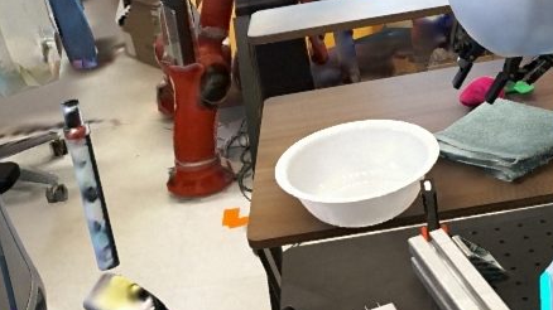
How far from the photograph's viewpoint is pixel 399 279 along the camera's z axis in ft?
3.109

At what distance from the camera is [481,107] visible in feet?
4.214

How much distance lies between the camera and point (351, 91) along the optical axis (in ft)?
4.872

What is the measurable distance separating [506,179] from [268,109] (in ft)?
1.594

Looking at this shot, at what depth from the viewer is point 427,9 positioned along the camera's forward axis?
4.576 feet

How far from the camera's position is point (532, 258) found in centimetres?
90.9

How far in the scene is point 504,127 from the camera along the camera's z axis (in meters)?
1.220

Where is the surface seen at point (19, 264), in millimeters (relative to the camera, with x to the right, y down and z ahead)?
(-433, 183, 1555)

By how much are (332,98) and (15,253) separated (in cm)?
59.8

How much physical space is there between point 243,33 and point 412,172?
1.629ft

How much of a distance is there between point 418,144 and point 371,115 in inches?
9.72

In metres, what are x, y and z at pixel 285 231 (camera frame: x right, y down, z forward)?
(0.013, 0.097, 1.140)

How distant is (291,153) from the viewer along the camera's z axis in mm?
1174

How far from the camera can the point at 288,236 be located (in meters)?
1.131

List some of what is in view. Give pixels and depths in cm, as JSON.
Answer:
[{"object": "white bowl", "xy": [357, 179], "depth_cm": 120.3}]
